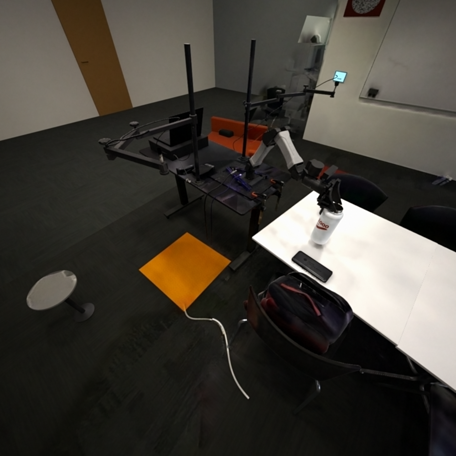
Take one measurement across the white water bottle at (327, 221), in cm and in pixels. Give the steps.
Real span ≈ 23.6 cm
Opposite edges: (314, 242), (339, 203)
Apparent span = √((339 − 314)² + (242 − 203)²) = 46 px
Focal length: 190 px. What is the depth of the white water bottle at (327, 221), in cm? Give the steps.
Distance = focal length × real span / apparent span = 190 × 23.6 / 46 = 97.5 cm
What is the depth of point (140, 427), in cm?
110.4
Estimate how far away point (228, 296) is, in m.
1.644
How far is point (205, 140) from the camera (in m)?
1.749
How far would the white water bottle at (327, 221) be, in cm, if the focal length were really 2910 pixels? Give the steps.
Distance = focal length × real span / apparent span = 2910 × 23.6 / 46 = 1493.0 cm
